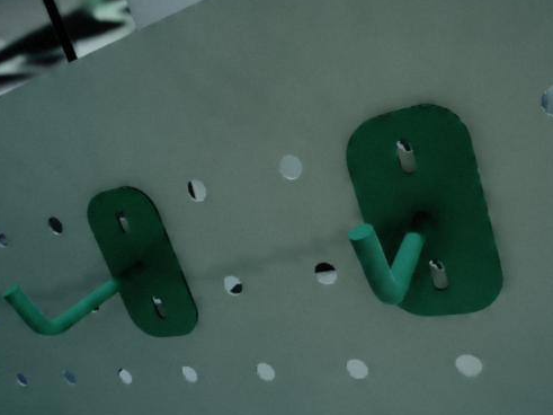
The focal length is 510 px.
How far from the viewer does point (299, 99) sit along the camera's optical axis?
0.104m

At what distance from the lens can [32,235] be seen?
0.499 ft

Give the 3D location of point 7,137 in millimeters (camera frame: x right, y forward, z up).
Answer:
(-75, 141, 20)

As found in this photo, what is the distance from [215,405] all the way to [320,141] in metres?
0.087

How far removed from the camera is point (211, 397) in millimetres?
146

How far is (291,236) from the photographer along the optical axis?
0.116m

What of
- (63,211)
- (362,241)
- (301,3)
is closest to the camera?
(362,241)

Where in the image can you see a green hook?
(454, 229)

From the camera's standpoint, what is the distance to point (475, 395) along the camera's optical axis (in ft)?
0.366

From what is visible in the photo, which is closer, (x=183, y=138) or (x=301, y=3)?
(x=301, y=3)

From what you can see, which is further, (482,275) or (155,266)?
(155,266)

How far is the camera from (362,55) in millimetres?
96

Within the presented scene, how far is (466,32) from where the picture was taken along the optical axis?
0.288ft

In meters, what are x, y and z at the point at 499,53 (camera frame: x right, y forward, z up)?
(0.038, 0.087, 0.026)

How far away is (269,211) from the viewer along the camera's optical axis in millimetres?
116

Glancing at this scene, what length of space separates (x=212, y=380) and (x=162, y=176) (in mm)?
61

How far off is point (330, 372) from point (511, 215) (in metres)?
0.059
